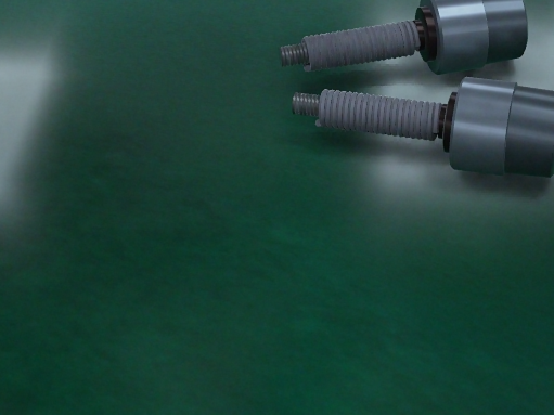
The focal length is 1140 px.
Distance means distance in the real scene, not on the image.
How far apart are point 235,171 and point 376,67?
0.08 meters

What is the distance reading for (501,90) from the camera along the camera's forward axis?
37.5cm

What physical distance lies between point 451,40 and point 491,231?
84 mm

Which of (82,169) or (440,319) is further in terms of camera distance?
(82,169)

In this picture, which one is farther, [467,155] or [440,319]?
[467,155]

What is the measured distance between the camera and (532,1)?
0.48 metres

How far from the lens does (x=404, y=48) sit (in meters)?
0.43

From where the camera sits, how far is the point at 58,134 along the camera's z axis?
42.3 cm

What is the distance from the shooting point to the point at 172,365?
33.5 cm

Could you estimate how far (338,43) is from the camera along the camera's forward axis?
42.4 centimetres

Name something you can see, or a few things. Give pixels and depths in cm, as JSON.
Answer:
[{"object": "grey metal cylinder", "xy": [501, 127], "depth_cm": 37.0}, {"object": "grey coil spring", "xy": [402, 118], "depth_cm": 38.9}]

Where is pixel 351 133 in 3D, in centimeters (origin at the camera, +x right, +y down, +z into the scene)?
(2.7, -2.7, 41.5)

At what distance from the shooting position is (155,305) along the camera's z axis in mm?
354

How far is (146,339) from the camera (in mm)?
343

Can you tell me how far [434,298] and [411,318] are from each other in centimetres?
1.1

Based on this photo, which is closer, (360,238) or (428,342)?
(428,342)

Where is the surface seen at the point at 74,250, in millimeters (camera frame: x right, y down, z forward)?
(-67, 14, 374)

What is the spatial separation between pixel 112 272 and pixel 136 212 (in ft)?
0.10
